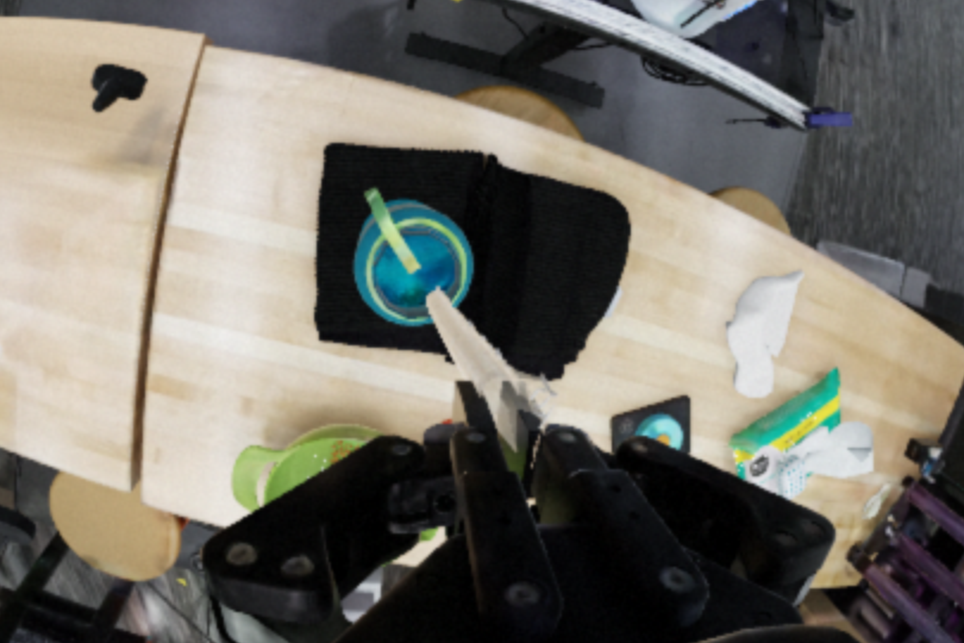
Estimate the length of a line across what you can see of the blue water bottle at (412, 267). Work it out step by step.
Physical size ≈ 9.1 cm
Edges: (404, 323), (423, 205)
Apparent size = sqrt((423 - 404)^2 + (323 - 205)^2) = 120 px
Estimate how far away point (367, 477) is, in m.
0.107
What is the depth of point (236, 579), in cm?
7.7
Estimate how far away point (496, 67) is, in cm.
133.9
